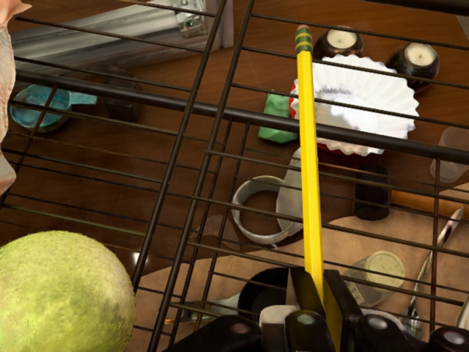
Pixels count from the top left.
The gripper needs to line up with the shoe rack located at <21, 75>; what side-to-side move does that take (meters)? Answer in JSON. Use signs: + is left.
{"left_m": 0.254}
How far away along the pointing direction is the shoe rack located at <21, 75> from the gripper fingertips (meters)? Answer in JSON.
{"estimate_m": 0.322}
